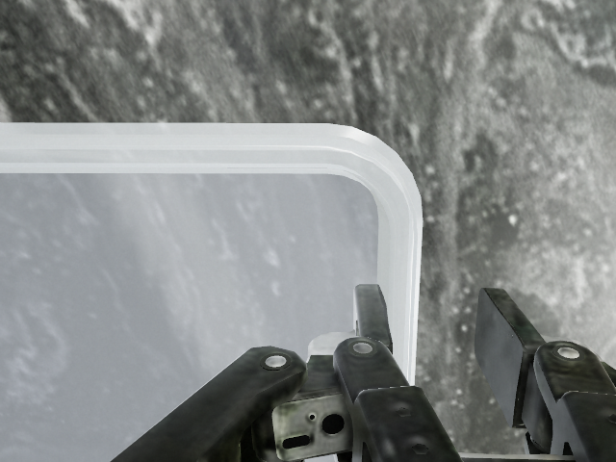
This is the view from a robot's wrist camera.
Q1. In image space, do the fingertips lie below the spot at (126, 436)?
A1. No

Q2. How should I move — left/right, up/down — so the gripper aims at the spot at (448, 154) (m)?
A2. Right by 0.006 m; up by 0.044 m

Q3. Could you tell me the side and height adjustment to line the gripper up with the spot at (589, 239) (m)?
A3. Right by 0.051 m; up by 0.018 m

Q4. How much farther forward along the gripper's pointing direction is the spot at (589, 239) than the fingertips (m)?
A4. 0.016 m

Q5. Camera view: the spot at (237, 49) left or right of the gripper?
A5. Left

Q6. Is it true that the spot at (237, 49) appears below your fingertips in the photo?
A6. No

